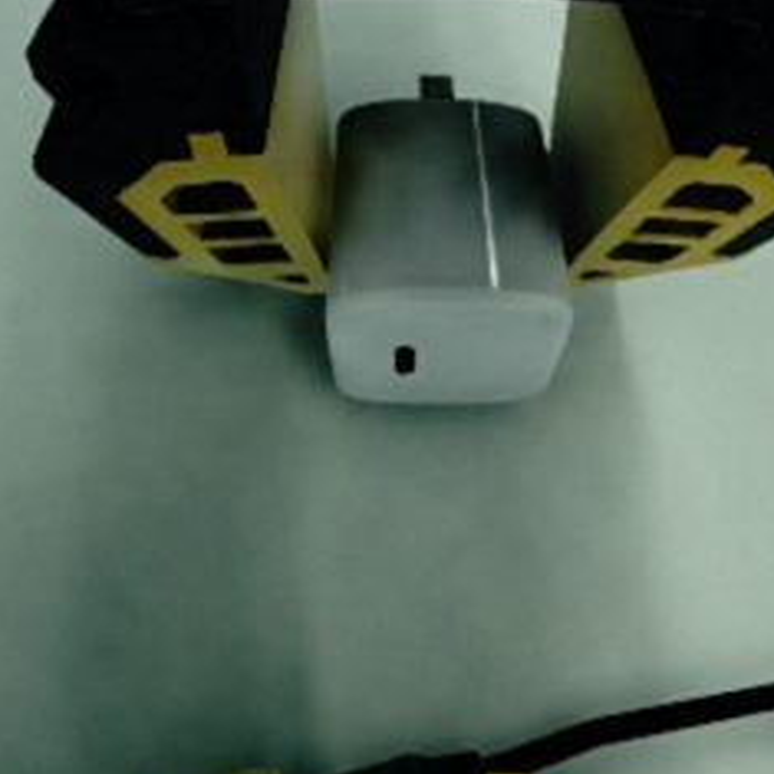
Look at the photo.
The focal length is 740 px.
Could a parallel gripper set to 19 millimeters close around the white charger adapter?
Nope.
